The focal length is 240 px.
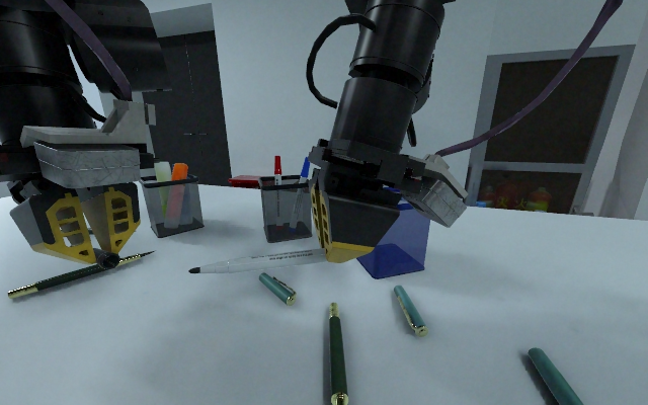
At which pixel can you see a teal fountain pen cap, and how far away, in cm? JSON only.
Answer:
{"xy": [563, 391], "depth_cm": 16.0}

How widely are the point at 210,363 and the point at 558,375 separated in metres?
0.261

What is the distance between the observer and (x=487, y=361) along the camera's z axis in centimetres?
19.2

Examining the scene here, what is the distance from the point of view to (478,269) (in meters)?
0.319

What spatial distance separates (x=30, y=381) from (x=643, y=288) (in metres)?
0.611

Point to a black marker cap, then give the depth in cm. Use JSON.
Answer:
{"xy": [108, 261], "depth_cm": 21.3}

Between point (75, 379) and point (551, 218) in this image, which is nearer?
point (75, 379)

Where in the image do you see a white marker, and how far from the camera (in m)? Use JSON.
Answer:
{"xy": [227, 265], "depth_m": 0.185}

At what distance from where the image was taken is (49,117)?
0.182m

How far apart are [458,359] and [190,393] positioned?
20.7 centimetres

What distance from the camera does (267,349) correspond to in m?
0.203

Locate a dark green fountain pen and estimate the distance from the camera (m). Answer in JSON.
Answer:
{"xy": [337, 380], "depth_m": 0.166}

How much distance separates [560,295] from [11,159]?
1.677ft

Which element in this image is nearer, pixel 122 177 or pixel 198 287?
pixel 122 177

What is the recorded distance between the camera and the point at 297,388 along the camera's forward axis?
17.2 centimetres

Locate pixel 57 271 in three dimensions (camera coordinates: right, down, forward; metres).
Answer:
(-0.357, 0.093, 0.317)

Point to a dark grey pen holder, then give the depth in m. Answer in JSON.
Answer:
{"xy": [290, 216], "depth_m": 0.394}

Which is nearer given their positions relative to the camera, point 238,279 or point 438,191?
point 438,191

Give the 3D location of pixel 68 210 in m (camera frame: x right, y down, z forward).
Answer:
(-0.208, 0.006, 0.192)

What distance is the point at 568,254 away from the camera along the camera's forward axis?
358mm

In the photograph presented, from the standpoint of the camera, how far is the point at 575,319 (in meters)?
0.235

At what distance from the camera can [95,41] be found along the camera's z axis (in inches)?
5.57
